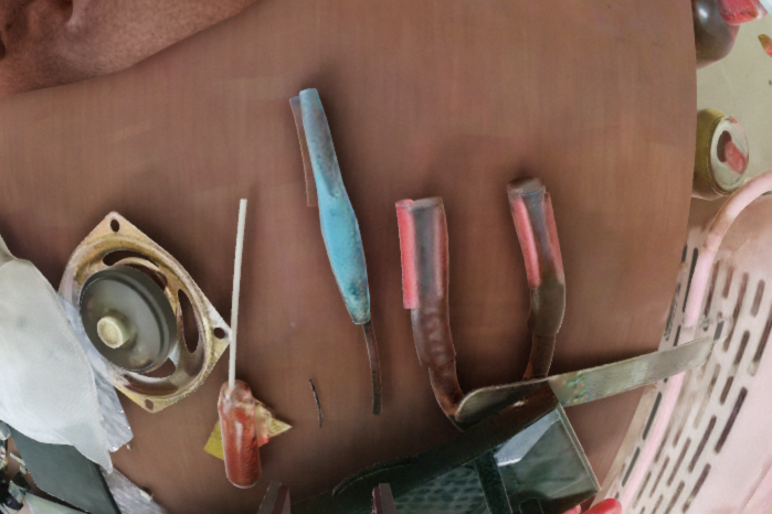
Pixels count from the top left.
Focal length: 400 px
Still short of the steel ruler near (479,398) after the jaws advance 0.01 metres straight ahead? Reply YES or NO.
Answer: YES.
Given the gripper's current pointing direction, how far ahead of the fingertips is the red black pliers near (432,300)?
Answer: 0.016 metres in the pointing direction.
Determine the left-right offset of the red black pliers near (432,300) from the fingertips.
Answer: 0.037 metres right.
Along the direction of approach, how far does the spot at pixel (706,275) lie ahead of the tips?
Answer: Looks like 0.074 metres.
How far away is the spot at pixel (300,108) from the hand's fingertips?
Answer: About 0.144 metres.
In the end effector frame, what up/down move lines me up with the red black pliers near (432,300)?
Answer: Jog 0.075 metres up.
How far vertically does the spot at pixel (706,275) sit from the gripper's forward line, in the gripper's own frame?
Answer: The spot at pixel (706,275) is 0.072 metres up.
